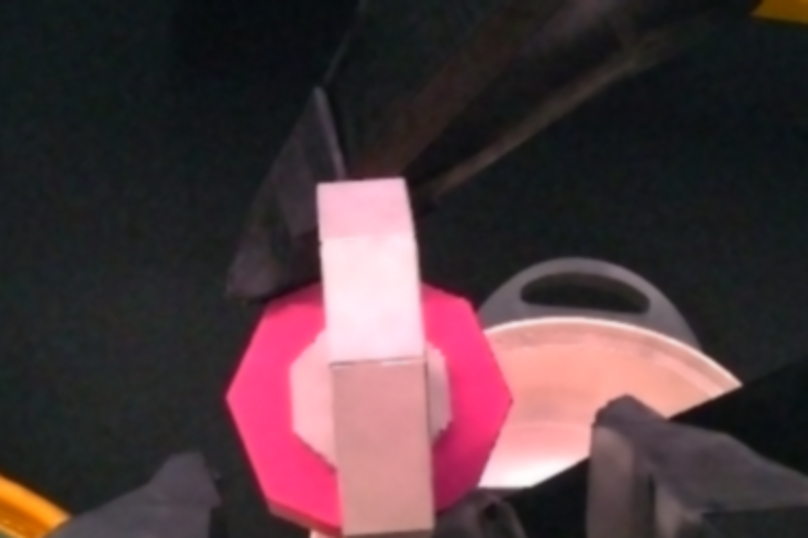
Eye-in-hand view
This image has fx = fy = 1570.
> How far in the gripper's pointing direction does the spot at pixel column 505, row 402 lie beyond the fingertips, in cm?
4 cm
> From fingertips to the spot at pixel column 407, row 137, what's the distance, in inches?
2 in
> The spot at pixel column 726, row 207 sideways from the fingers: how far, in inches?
right: 4 in
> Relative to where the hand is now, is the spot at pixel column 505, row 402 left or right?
right
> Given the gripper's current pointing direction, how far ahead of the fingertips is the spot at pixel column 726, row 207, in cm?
25 cm
